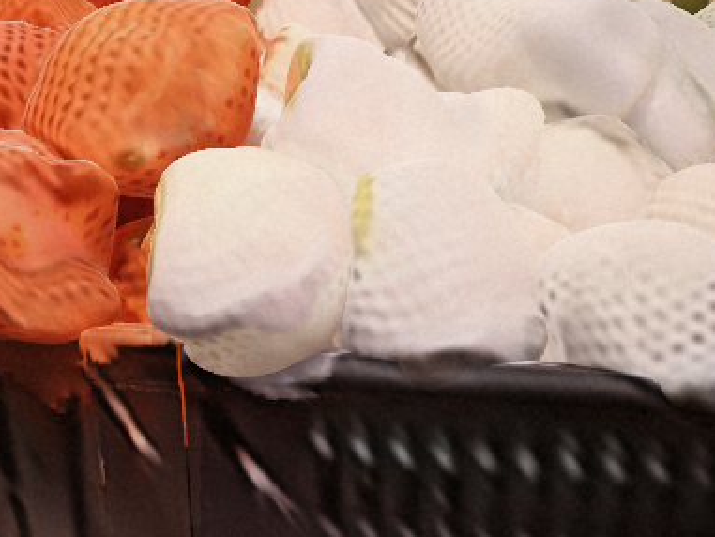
Operator: How far back from the lens is point (312,57) (centimetres)?
Robot: about 44.5 centimetres
Operator: Order point (648,128) and point (282,198) by distance to the camera: which is closest?
Robot: point (282,198)
Operator: How far do you reckon point (25,241) is from point (282,198) (centimetres)?
Robot: about 10.6 centimetres
